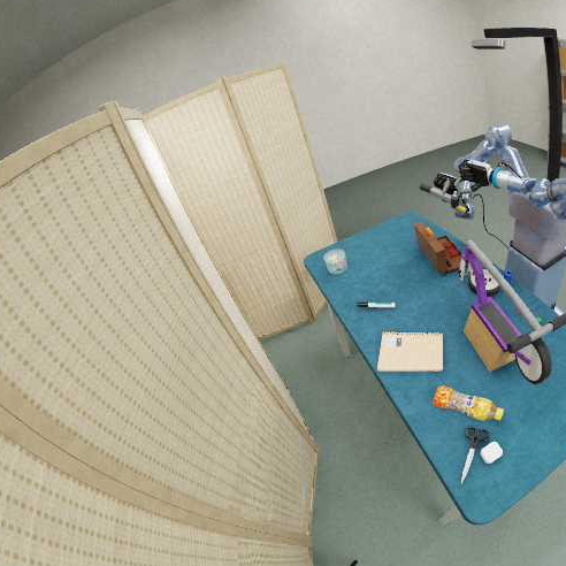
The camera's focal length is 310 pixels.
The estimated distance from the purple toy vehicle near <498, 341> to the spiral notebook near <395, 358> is 13.3 inches.
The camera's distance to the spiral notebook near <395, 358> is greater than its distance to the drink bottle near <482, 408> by 11.1 inches.
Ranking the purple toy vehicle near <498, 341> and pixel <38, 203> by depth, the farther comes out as the purple toy vehicle near <498, 341>.
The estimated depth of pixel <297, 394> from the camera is 73.6 inches.
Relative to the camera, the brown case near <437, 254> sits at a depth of 42.2 inches.
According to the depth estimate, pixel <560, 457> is 18.8 inches from the camera.
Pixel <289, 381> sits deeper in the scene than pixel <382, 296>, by 31.3 inches.
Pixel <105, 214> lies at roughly 19.1 inches from the camera.
